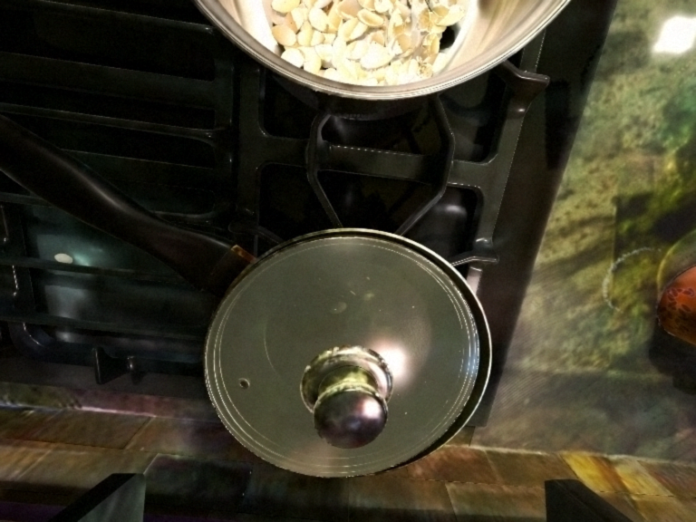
between the glass pot lid at (366, 363) and the grate at (252, 104) which is further from camera
Reply in plain English. It's the grate.
Distance of the spot at pixel (493, 501) from the lens? Reply in plain English. The depth is 28.7cm.
Tell me the depth offset from the spot at pixel (444, 227) to the spot at pixel (659, 441). Reply in plain English. Around 7.3cm deeper.
What is the depth value of the spot at pixel (146, 402)? Reply in plain English. Somewhere near 32.6cm.
what depth is the spot at pixel (577, 29) at
Reply in plain English. Around 23.4cm.
Can you tell how far the spot at pixel (37, 61) is from the camera? Reply in plain English. 21.3cm.
For this image, determine the depth of the spot at pixel (598, 117). Reply in plain English. Approximately 25.2cm.
What's the straight distance from the grate at (252, 104) over to the glass pot lid at (366, 363)? Reply in plain English. I'd say 21.1cm.
